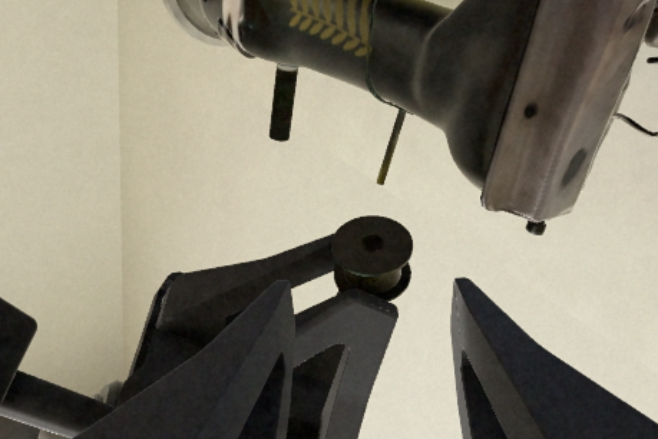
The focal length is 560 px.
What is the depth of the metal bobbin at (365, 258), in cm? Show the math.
Real span ≈ 1.8 cm
Opposite edges: (334, 258), (409, 258)
Span in pixels = 409 − 334 = 75 px
Distance from the camera = focal length × real span ÷ span in pixels = 560 × 1.8 ÷ 75 = 13.4 cm
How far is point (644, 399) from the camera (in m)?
0.545
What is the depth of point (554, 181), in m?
0.231
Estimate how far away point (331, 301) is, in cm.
13.7
